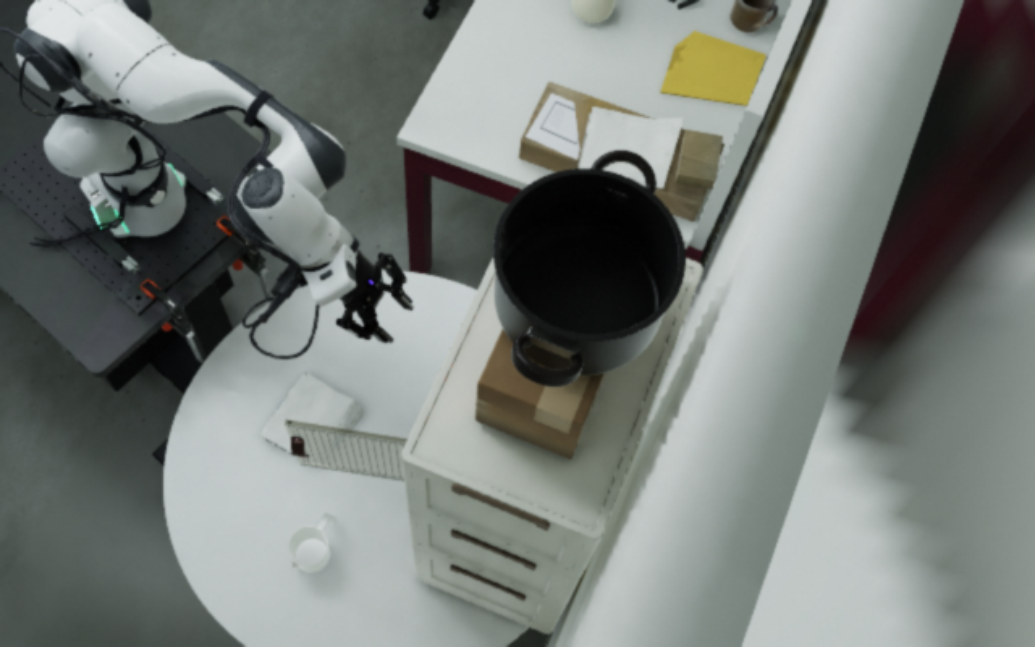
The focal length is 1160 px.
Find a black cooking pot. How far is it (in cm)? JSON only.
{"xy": [599, 295], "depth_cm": 157.9}
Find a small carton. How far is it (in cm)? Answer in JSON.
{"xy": [694, 143], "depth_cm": 268.5}
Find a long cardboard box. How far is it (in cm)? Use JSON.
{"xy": [531, 149], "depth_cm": 272.6}
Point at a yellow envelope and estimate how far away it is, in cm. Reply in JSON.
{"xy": [720, 60], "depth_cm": 292.8}
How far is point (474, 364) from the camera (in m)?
1.696
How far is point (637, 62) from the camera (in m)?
2.918
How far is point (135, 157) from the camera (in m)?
2.151
